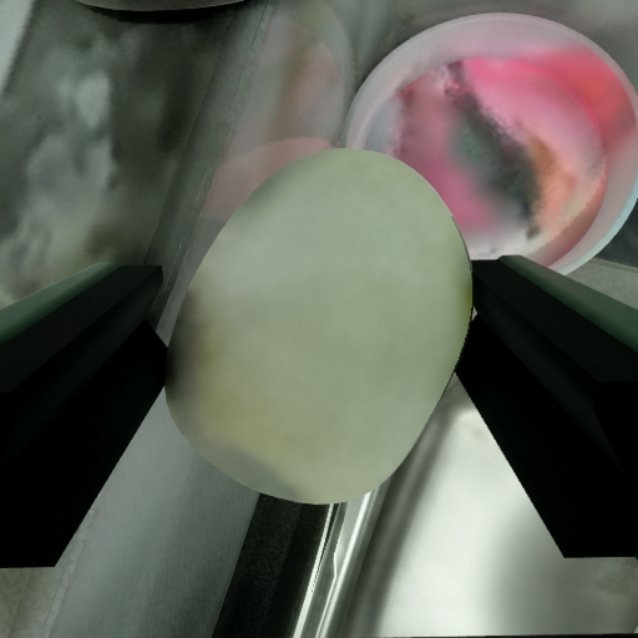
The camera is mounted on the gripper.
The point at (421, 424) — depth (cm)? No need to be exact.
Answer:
8 cm
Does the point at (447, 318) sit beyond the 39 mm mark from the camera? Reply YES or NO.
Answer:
YES
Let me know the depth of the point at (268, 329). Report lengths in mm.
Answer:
87 mm
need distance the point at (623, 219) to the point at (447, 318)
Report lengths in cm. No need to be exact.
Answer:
14 cm
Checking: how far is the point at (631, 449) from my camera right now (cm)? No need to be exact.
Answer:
5 cm
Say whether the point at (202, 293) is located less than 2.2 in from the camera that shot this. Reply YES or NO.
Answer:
NO
